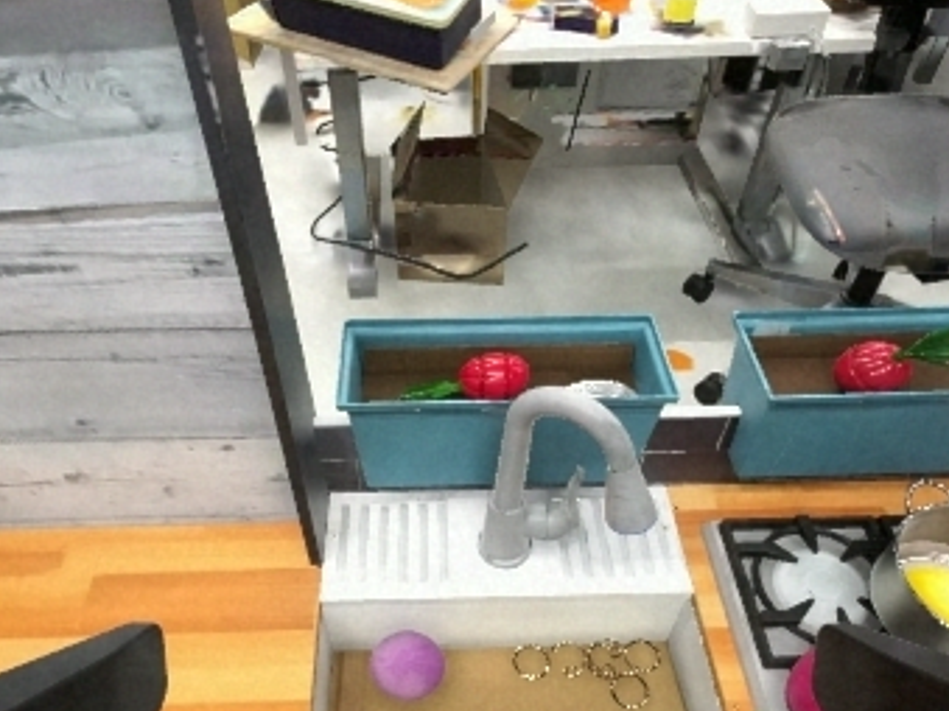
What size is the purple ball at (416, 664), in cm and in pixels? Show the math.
Actual size ≈ 6.8 cm
Edges: (369, 664), (445, 664)
Apparent size = 445 - 369 = 76 px
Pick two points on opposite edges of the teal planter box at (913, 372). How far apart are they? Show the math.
Actual size ≈ 14.4 cm
Edges: (912, 308), (917, 472)
Apparent size = √((917 - 912)² + (472 - 308)²) = 164 px
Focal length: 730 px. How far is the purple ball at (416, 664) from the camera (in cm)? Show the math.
Distance from the camera = focal length × actual size / apparent size = 730 × 6.8 / 76 = 65.3 cm
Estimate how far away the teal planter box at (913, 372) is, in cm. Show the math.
Distance from the camera = focal length × actual size / apparent size = 730 × 14.4 / 164 = 64.1 cm
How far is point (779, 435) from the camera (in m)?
0.601
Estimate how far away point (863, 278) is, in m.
1.491
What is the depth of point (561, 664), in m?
0.697
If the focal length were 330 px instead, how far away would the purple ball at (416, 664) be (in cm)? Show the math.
Distance from the camera = focal length × actual size / apparent size = 330 × 6.8 / 76 = 29.5 cm
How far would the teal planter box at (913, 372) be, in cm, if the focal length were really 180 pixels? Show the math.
Distance from the camera = focal length × actual size / apparent size = 180 × 14.4 / 164 = 15.8 cm
